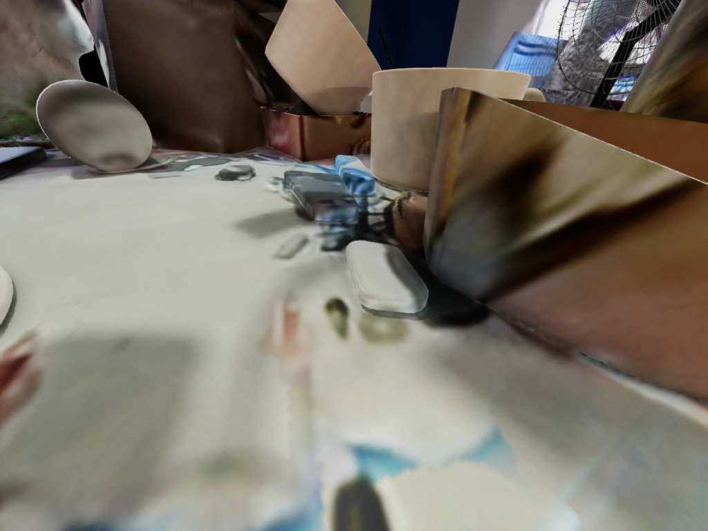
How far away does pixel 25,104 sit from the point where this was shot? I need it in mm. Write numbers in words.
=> Two hundred sixty-three millimetres.
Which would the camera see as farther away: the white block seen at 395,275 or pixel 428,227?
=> Pixel 428,227.
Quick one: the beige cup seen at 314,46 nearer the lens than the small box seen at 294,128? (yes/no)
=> Yes.
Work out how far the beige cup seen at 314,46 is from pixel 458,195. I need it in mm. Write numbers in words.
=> Two hundred twenty-nine millimetres.
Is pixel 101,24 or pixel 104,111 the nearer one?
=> Pixel 104,111.
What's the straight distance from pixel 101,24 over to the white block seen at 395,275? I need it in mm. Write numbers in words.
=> Four hundred sixty-two millimetres.
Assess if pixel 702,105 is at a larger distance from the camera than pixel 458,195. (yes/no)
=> Yes.
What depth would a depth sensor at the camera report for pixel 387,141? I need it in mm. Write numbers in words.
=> One hundred seventy-five millimetres.
